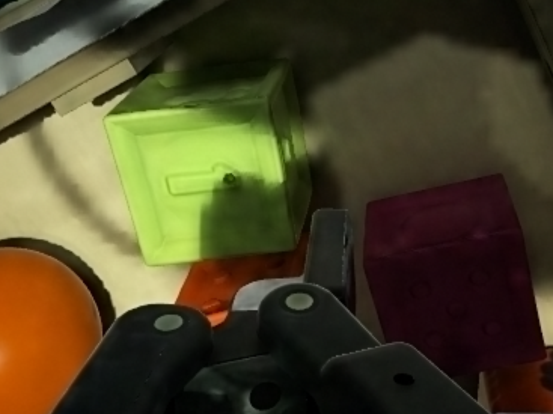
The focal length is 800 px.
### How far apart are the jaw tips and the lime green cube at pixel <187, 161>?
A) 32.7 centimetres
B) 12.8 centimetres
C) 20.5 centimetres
B) 12.8 centimetres

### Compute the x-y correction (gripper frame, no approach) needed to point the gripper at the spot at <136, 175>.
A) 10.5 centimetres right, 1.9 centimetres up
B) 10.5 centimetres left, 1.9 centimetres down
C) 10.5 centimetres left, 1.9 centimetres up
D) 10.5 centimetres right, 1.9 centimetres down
B) 10.5 centimetres left, 1.9 centimetres down

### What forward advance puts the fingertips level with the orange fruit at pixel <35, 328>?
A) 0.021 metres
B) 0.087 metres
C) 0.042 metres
B) 0.087 metres

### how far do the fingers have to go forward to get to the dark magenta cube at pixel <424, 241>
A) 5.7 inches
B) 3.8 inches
B) 3.8 inches

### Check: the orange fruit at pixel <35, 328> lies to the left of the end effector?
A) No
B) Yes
B) Yes

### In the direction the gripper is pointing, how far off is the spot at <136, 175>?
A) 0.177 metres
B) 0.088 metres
B) 0.088 metres

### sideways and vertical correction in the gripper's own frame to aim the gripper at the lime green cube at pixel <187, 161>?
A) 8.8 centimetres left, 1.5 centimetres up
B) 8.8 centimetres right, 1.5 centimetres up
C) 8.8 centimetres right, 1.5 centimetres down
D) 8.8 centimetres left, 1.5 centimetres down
D) 8.8 centimetres left, 1.5 centimetres down

